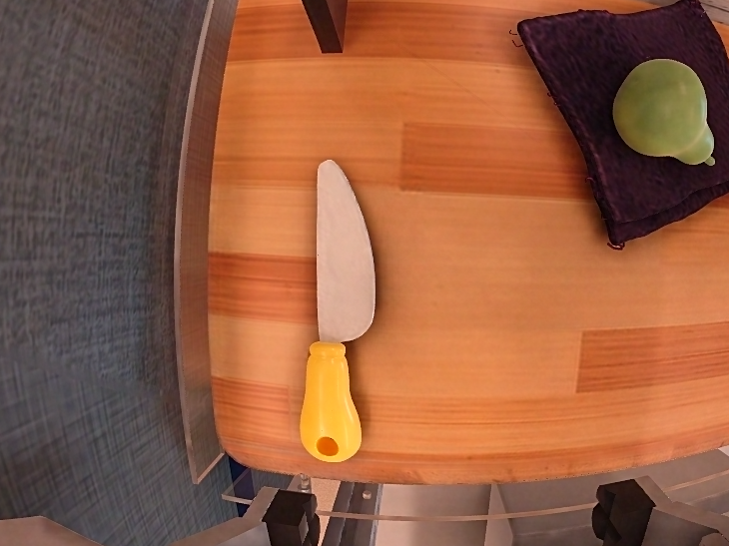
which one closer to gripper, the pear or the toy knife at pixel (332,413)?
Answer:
the toy knife
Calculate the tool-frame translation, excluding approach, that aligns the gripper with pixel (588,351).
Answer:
right by 0.065 metres and up by 0.021 metres
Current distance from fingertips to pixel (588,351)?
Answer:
0.106 metres
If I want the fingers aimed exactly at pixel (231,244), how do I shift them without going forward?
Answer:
left by 0.096 metres and up by 0.070 metres
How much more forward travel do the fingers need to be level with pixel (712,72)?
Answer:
0.071 metres
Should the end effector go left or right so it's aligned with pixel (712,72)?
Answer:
right
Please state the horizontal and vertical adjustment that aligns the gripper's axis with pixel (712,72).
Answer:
right by 0.134 metres and up by 0.154 metres
